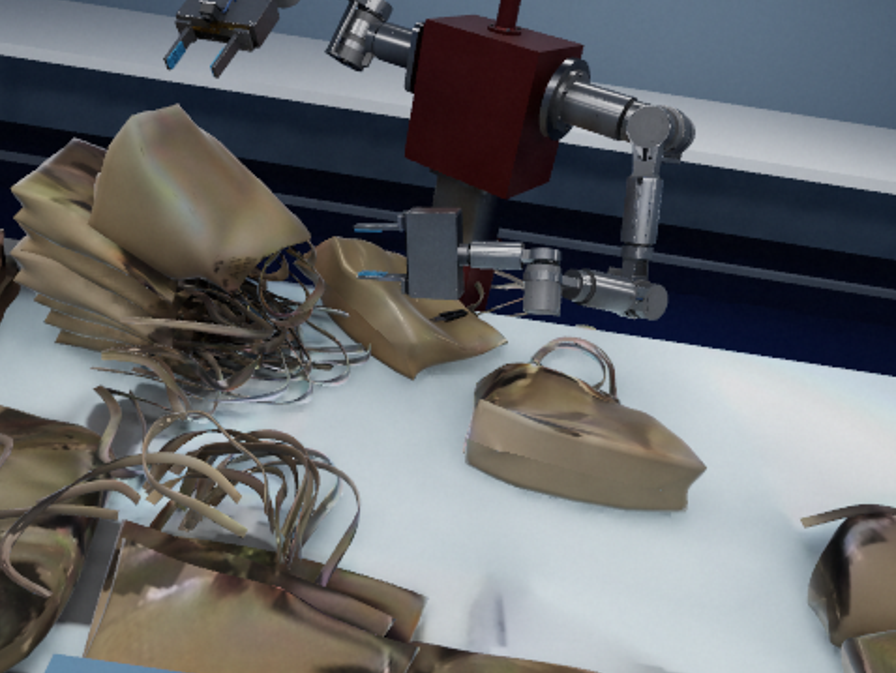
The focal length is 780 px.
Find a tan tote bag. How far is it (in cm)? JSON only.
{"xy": [165, 182], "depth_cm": 113.2}
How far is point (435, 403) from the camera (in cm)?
139.8
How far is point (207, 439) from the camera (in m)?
1.237
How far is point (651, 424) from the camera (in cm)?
124.9
